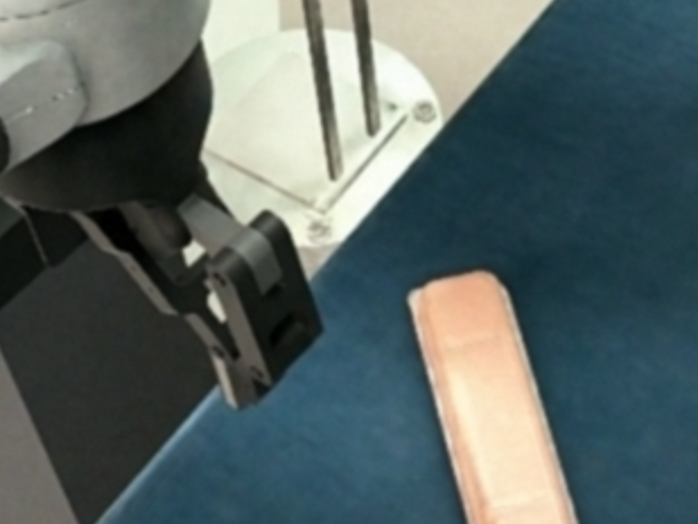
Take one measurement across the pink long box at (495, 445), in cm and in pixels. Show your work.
Actual span: about 4.6 cm
Opposite edges: (456, 456), (544, 432)
Span in pixels = sqrt((544 - 456)^2 + (456 - 432)^2) = 91 px
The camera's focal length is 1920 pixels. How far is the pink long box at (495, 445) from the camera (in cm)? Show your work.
Distance from the camera = focal length * actual span / span in pixels = 1920 * 4.6 / 91 = 97.1 cm
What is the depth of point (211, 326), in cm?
59.6
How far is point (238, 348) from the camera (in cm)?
60.2
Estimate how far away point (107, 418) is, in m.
1.235
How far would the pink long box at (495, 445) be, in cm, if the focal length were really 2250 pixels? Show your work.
Distance from the camera = focal length * actual span / span in pixels = 2250 * 4.6 / 91 = 113.7 cm
